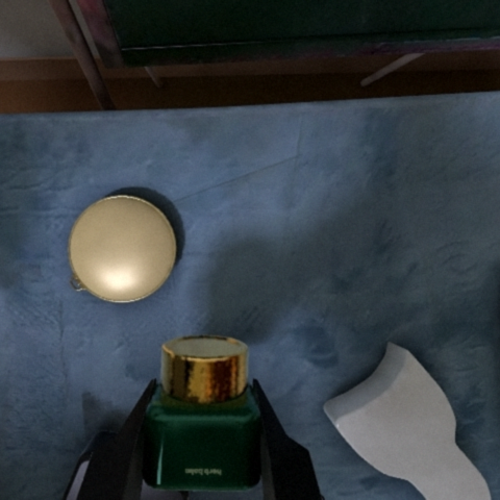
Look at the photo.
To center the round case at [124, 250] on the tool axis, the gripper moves 4cm left and 3cm up.
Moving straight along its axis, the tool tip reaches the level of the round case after 5cm.
